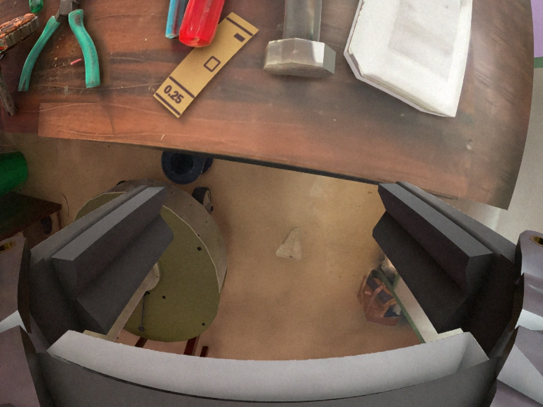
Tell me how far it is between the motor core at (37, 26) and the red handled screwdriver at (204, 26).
0.202 m.

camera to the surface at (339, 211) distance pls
1.042 m.

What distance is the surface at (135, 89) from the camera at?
0.194 m.

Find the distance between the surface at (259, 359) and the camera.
1.337 m.

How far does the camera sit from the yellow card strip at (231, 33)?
0.179 m.

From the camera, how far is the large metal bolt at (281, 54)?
0.151 m.

